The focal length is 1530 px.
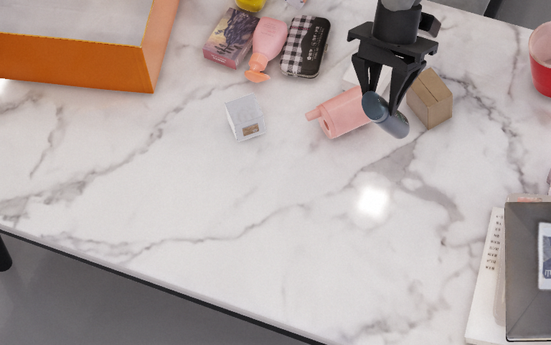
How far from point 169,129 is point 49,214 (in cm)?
20.8

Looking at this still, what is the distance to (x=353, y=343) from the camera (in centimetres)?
195.6

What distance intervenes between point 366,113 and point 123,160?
1.256 ft

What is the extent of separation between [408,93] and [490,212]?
0.672 feet

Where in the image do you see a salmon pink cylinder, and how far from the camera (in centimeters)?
(346, 106), 208.7 centimeters

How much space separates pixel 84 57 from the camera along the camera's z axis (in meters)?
2.141

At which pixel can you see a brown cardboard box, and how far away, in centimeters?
(435, 109), 208.4 centimeters

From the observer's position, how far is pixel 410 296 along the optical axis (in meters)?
1.984

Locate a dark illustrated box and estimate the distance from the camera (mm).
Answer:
(219, 43), 2200 mm

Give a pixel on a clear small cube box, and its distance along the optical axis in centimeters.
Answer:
(247, 120), 210.1 centimeters

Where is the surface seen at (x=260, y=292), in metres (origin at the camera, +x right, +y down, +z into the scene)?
(-0.019, 0.157, 2.007)

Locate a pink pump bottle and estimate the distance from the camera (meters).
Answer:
(269, 39), 2.179 meters

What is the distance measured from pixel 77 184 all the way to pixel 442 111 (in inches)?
20.19

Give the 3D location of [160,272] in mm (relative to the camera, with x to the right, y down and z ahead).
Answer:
(-153, 133, 2036)

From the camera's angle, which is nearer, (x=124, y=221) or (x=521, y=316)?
(x=521, y=316)

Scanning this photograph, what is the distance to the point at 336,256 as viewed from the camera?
2.026 m

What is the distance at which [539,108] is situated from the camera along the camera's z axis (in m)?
2.120

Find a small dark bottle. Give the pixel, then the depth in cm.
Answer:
(379, 111), 194.2 cm

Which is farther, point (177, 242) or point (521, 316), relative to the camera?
point (177, 242)

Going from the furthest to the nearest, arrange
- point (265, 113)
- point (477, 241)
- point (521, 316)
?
point (265, 113) → point (477, 241) → point (521, 316)

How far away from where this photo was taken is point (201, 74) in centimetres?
220.3

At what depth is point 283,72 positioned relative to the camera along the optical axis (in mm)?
2184

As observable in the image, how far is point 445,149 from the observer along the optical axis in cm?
209.8
